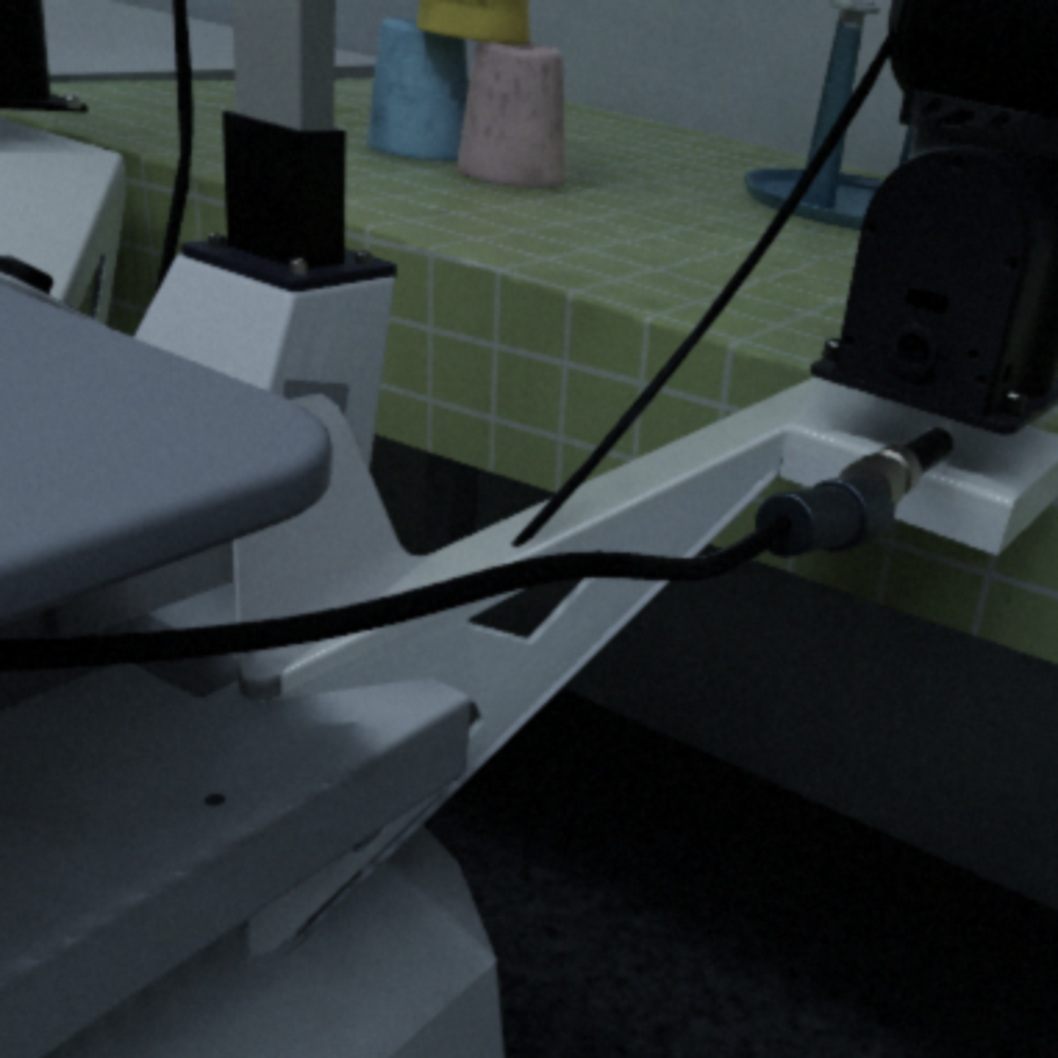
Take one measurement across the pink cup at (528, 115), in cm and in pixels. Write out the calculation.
Actual size ≈ 6.6 cm
Edges: (464, 112), (563, 118)
Size in pixels = √((563 − 464)² + (118 − 112)²) = 99 px
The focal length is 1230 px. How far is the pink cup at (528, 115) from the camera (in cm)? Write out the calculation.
Depth = focal length × actual size ÷ size in pixels = 1230 × 6.6 ÷ 99 = 82.0 cm
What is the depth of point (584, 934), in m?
1.287
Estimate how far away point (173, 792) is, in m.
0.366
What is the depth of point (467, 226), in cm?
70.9
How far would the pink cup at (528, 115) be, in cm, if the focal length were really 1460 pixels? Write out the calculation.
Depth = focal length × actual size ÷ size in pixels = 1460 × 6.6 ÷ 99 = 97.3 cm
